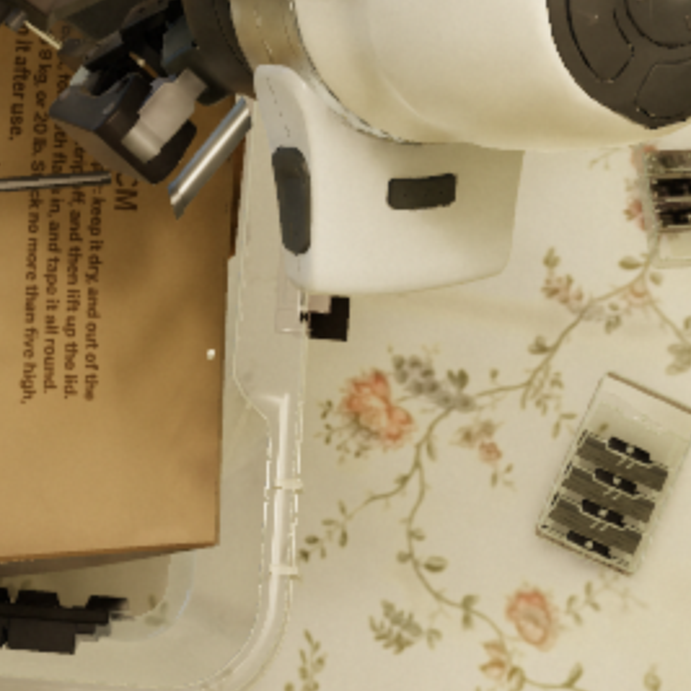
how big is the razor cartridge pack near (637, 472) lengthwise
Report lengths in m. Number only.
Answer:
0.08
